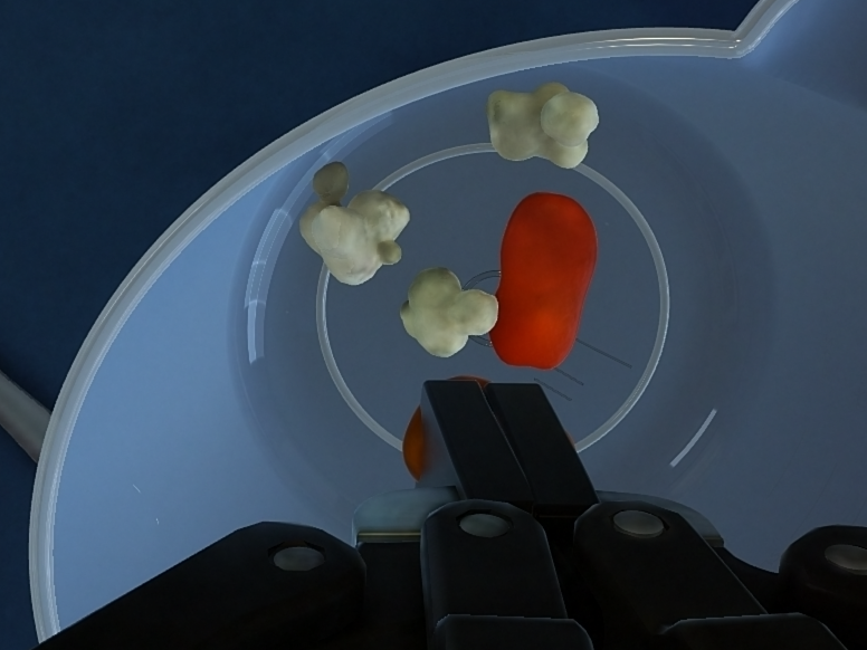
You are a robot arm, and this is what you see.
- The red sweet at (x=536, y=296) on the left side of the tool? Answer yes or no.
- no
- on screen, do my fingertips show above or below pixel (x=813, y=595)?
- The fingertips appear above pixel (x=813, y=595) in the picture.
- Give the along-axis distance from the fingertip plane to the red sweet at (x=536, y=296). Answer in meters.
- Looks like 0.089 meters.
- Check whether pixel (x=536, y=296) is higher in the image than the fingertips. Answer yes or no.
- Yes.
